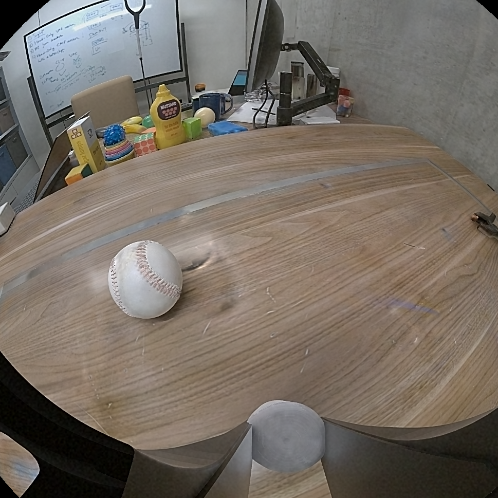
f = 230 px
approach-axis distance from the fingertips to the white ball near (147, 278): 9.3 cm
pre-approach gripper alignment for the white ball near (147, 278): left by 10.1 cm, then up by 4.4 cm
